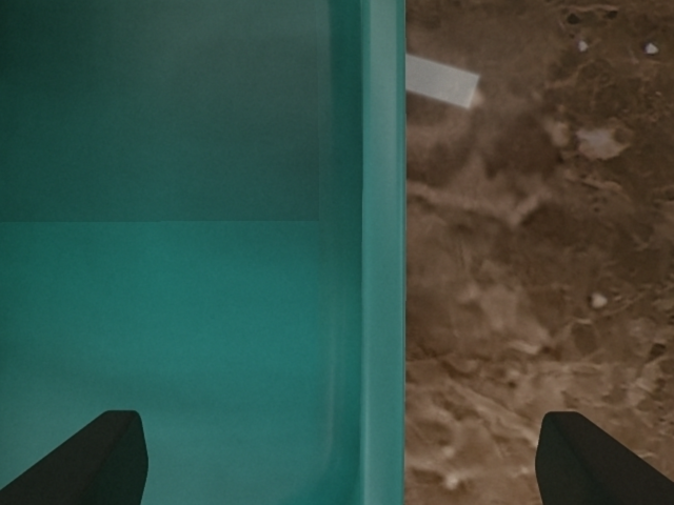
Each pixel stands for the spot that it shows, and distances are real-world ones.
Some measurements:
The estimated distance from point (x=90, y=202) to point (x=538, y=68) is 160mm.
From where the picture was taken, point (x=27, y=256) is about 205mm away.
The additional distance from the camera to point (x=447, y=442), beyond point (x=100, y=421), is 124mm.
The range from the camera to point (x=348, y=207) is 194mm.
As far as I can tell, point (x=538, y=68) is 198mm from the camera.
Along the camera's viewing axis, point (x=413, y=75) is 201mm out.
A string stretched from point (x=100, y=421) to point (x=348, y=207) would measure 132mm.
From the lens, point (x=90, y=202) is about 204mm away.
